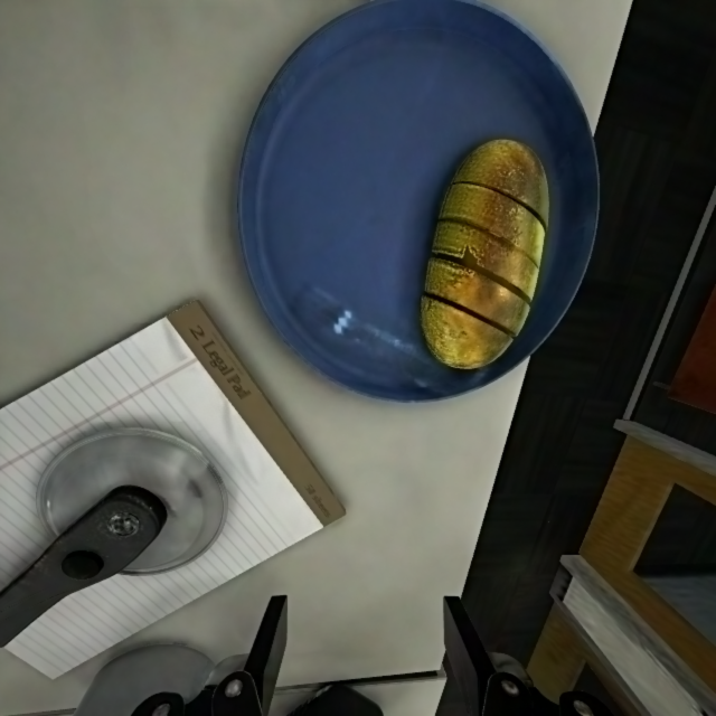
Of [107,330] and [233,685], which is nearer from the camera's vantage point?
[233,685]

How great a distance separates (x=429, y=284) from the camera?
0.703ft

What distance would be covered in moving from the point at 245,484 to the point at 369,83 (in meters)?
0.298

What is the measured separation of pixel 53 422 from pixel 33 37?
22.6 centimetres

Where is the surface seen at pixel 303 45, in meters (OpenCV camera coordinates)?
(-0.030, -0.171, 0.161)

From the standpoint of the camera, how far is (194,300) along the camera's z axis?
0.672 feet

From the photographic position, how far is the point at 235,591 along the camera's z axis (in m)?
0.274

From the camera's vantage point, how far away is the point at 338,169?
194 mm

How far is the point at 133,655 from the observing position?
263 millimetres

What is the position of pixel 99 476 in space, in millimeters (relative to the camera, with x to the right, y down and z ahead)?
(-180, 82, 205)

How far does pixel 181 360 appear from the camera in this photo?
0.679 feet

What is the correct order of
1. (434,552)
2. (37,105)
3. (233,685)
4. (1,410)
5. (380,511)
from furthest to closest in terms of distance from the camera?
1. (434,552)
2. (380,511)
3. (1,410)
4. (37,105)
5. (233,685)

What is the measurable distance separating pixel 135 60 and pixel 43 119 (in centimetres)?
6.3

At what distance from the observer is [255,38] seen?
17.3cm

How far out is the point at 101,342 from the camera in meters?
0.203

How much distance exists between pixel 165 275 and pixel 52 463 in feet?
0.502

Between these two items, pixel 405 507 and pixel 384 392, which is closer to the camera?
pixel 384 392
